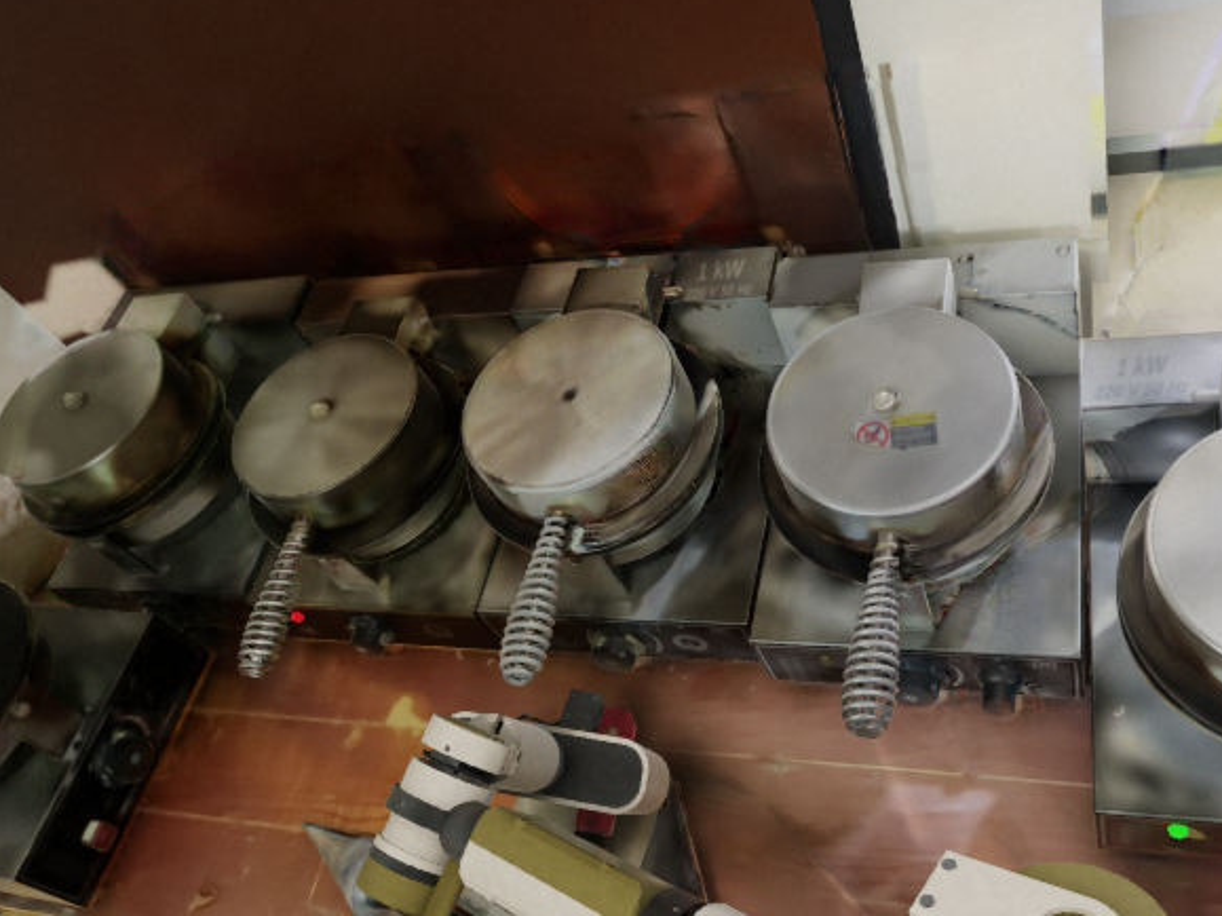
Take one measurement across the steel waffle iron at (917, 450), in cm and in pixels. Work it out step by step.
Real span ≈ 35.1 cm
Endpoints: (917, 247), (917, 707)
Apparent span = 707 − 247 = 460 px
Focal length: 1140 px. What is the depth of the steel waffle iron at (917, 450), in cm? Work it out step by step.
Depth = focal length × real span / apparent span = 1140 × 35.1 / 460 = 87.0 cm
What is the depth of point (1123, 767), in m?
0.760
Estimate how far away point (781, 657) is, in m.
0.908
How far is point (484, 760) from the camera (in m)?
0.630
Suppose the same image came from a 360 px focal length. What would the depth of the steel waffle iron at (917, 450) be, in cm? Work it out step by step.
Depth = focal length × real span / apparent span = 360 × 35.1 / 460 = 27.5 cm
